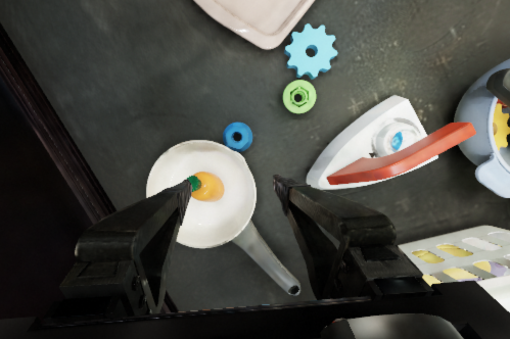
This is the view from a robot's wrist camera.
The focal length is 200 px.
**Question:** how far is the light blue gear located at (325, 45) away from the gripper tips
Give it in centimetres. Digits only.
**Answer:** 17.4

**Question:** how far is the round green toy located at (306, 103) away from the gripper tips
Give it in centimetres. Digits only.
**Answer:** 12.3

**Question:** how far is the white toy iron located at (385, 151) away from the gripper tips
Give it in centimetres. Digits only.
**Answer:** 15.4

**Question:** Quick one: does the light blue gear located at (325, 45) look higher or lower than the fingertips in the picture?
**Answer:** Higher

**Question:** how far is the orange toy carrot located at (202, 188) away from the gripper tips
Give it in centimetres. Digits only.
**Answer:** 7.0

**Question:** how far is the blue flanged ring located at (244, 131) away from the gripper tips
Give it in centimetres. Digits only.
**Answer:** 8.4

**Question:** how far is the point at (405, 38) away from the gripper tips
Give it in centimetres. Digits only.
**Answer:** 23.9

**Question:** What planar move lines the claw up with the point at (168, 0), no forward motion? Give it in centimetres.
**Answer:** left 6.4, up 12.8

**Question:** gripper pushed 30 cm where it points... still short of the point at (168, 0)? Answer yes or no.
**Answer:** No

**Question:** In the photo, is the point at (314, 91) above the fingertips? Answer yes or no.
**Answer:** Yes

